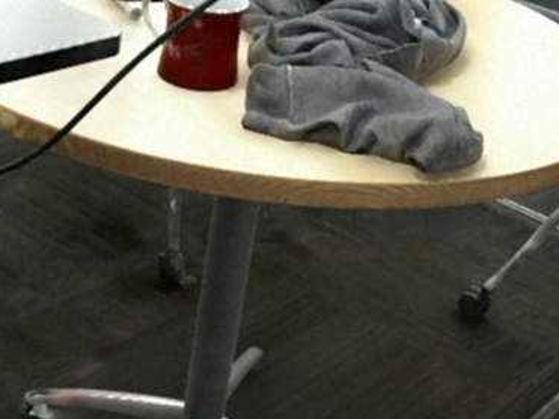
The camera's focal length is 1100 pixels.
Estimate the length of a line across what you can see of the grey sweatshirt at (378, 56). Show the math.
Actual size ≈ 26.4 cm
Edges: (247, 63), (459, 53)
Size in the image = √((459 - 247)² + (63 - 53)²) = 212 px
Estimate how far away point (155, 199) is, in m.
2.555
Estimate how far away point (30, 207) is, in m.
2.440
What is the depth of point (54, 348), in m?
1.982
